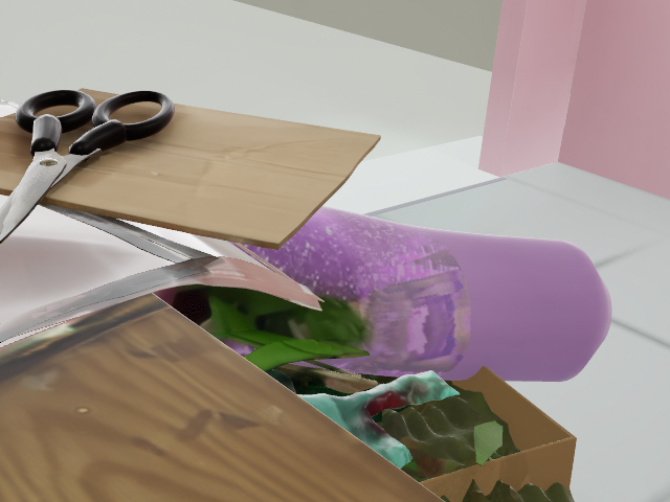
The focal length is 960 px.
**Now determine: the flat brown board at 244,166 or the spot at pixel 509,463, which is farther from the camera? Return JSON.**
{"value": "spot at pixel 509,463"}

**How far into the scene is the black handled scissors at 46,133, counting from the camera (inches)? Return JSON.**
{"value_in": 16.3}

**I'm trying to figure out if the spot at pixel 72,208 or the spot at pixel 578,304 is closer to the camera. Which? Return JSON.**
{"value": "spot at pixel 72,208"}

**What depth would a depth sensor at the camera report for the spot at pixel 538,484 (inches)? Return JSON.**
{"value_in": 27.3}

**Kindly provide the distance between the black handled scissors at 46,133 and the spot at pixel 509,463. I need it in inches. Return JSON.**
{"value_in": 16.1}

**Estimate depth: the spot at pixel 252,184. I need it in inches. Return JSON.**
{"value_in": 16.0}

